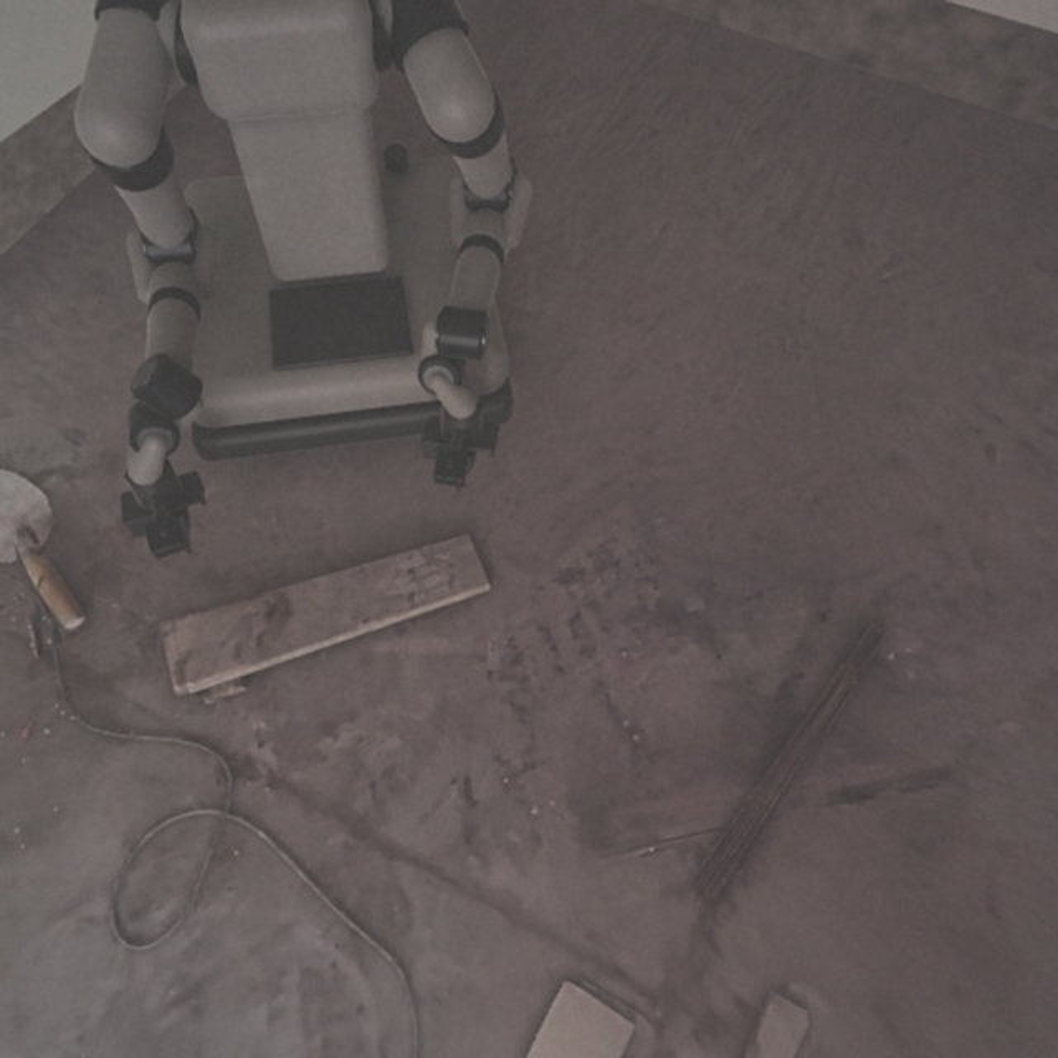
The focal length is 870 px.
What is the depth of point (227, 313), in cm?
127.8
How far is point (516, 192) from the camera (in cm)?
123.8
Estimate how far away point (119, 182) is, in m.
0.99
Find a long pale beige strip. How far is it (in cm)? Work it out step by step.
Position in the image: (782, 1025)
Opposite edges: (757, 1024), (799, 1043)
Apparent size = √((799 − 757)² + (1043 − 1024)²) = 46 px
True size ≈ 5.1 cm
Depth = focal length × true size / apparent size = 870 × 5.1 / 46 = 96.5 cm
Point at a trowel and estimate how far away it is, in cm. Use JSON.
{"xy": [17, 500], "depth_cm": 132.6}
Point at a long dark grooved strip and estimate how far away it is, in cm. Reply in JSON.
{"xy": [815, 724], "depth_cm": 118.6}
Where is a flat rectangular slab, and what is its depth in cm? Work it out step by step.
Position in the image: (316, 612)
Opposite edges: (180, 657), (477, 554)
Apparent size = √((477 − 180)² + (657 − 554)²) = 314 px
True size ≈ 43.5 cm
Depth = focal length × true size / apparent size = 870 × 43.5 / 314 = 120.5 cm
